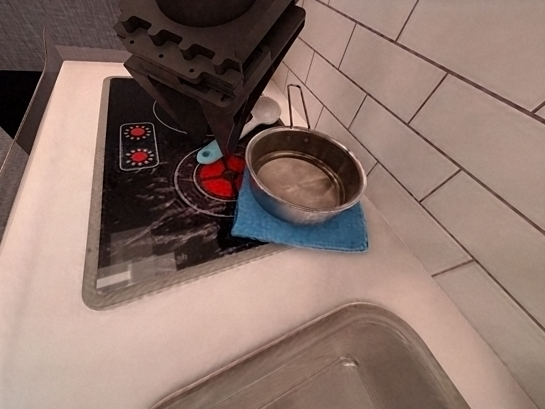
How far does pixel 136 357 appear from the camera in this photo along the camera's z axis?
103 mm

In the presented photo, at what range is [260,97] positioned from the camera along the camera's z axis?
24.2 cm

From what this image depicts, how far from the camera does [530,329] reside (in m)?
0.118

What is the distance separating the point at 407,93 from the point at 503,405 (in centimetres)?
21.0

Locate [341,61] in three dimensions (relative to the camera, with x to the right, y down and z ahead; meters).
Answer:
(0.069, -0.144, 0.200)

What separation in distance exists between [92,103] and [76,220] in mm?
154

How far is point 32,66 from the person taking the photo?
0.997 ft

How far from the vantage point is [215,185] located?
6.85 inches

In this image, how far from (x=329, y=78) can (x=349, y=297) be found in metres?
0.220

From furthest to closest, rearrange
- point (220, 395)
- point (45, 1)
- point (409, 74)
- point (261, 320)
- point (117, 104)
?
point (45, 1), point (117, 104), point (409, 74), point (261, 320), point (220, 395)

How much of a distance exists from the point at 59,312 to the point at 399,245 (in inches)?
9.42

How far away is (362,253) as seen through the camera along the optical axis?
165 mm

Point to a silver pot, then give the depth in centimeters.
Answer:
(318,190), 18.3 centimeters

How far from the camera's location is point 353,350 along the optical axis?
0.164m

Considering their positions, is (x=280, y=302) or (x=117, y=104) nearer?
(x=280, y=302)

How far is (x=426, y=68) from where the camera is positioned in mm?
138

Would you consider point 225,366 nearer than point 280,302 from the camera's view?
Yes

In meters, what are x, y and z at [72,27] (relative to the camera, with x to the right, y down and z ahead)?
(-0.291, -0.256, 0.289)
